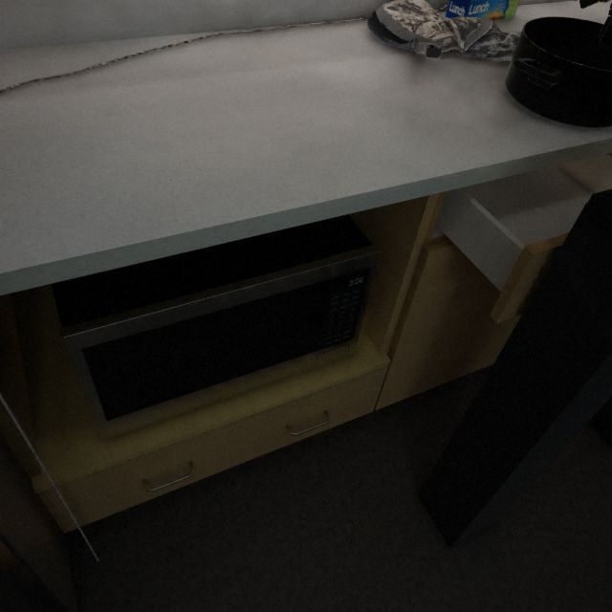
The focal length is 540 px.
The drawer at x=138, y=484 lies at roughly 1107 mm from the camera.
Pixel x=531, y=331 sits 848 mm from the camera.
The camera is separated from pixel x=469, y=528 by 1202 mm.
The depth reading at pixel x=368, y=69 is 1042 mm.
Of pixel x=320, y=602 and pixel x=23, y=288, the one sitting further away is pixel x=320, y=602.
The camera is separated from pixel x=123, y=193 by 707 mm.
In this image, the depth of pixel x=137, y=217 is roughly 677 mm.
